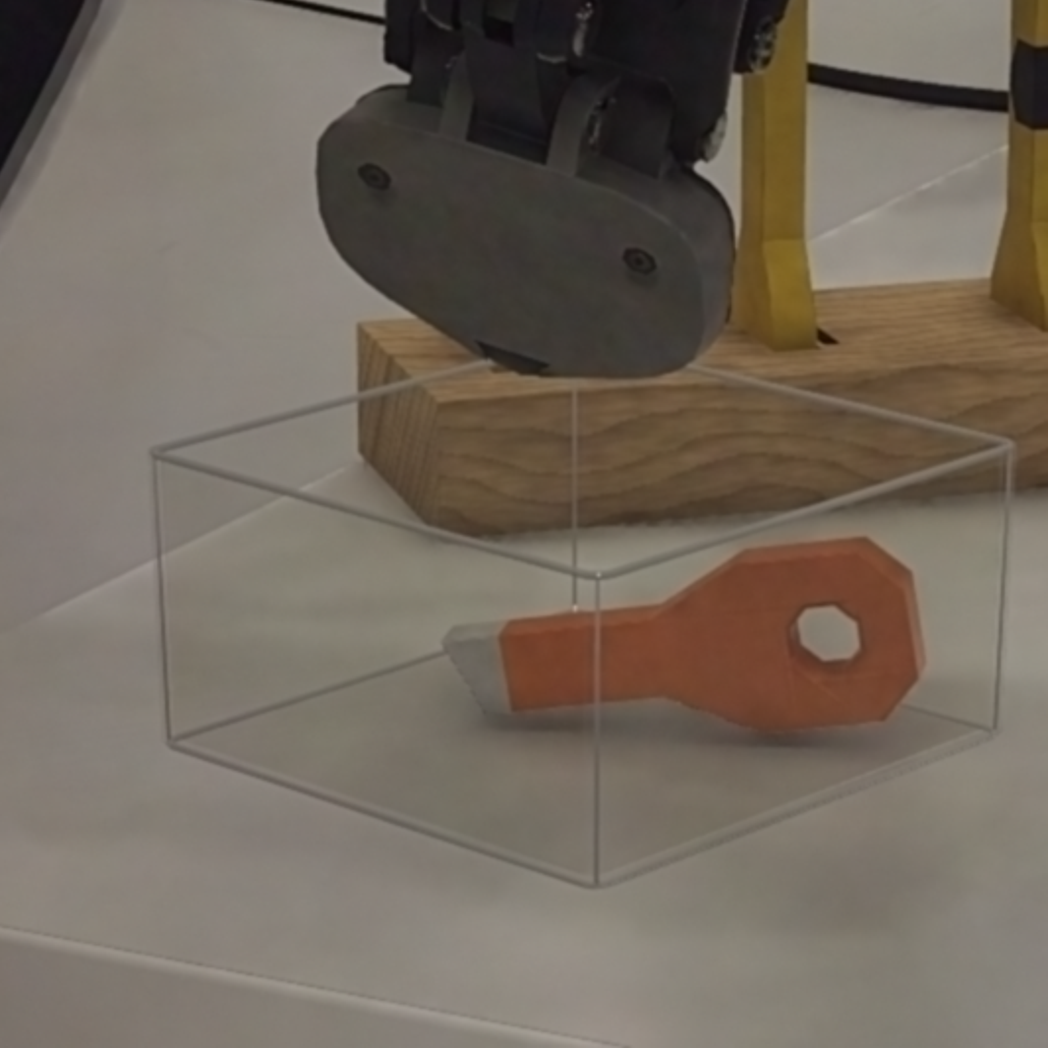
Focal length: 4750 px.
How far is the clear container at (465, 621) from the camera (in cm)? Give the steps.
True size ≈ 12.2 cm
Endpoints: (155, 613), (1006, 637)
Apparent size = √((1006 − 155)² + (637 − 613)²) = 851 px
Depth = focal length × true size ÷ apparent size = 4750 × 12.2 ÷ 851 = 68.1 cm
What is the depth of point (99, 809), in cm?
66.4
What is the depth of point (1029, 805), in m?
0.670
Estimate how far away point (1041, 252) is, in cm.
83.6
